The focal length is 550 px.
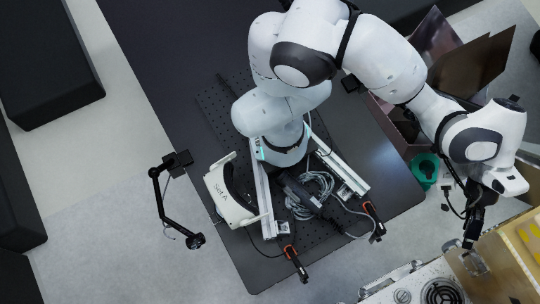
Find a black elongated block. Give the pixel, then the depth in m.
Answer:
(300, 190), 1.606 m

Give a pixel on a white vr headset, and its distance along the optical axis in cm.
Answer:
(225, 189), 151.3 cm

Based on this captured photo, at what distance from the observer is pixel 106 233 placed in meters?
2.360

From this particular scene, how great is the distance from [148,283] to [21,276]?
49.2 cm

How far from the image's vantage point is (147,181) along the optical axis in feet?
7.956

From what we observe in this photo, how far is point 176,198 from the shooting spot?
7.871 ft

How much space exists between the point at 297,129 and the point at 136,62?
0.683 metres

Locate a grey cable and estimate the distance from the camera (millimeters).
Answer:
[323,198], 1625 millimeters

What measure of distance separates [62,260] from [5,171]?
1.432 ft

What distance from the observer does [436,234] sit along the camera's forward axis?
7.616ft

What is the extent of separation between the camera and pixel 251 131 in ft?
4.217

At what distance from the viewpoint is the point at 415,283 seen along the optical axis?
171.3cm

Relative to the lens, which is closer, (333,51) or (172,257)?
(333,51)

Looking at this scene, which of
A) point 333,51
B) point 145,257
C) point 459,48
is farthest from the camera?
point 145,257

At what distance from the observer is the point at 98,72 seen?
2595mm

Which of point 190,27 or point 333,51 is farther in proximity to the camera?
point 190,27

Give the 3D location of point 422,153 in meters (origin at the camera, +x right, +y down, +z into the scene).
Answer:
(0.609, 0.004, 2.211)

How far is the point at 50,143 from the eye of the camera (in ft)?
8.176

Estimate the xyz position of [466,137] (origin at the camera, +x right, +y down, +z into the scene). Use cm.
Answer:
(38.5, -2.8, 108.8)

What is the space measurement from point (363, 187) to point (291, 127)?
0.344 m
